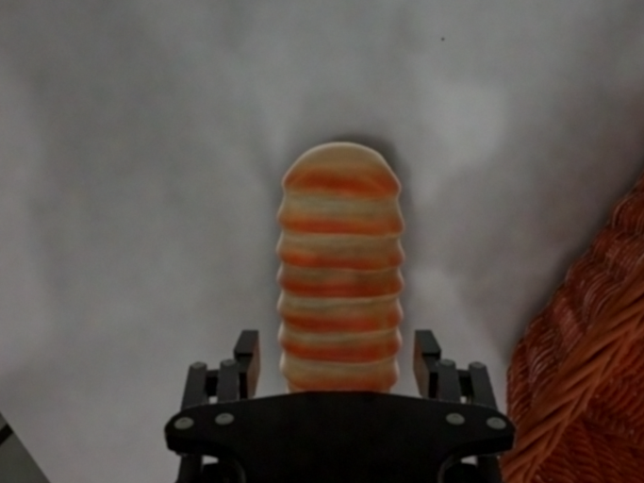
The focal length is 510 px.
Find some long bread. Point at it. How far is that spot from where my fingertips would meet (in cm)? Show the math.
Where the fingertips would meet: at (336, 352), depth ≈ 19.7 cm
Long bread: at (340, 180), depth ≈ 22.6 cm
Ahead = object depth - fingertip depth = 22.6 - 19.7 = 2.9 cm
Right of the fingertips ≈ 0.2 cm
Down from the fingertips ≈ -7.2 cm
Total distance = √(ahead² + right² + down²) = √(2.9² + 0.2² + (-7.2)²) = 7.8 cm
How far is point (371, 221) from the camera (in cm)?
23.1
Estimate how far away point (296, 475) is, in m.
0.111
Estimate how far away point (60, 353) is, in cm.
29.6
